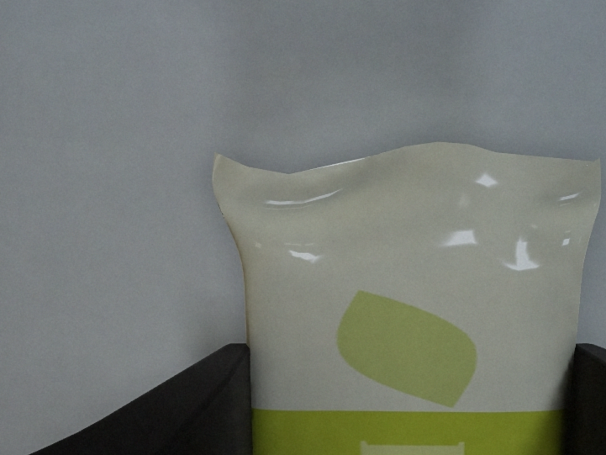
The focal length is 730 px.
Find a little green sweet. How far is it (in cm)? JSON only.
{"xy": [353, 309], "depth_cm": 7.6}
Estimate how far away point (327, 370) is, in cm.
7.8
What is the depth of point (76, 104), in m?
0.115
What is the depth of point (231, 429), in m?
0.065
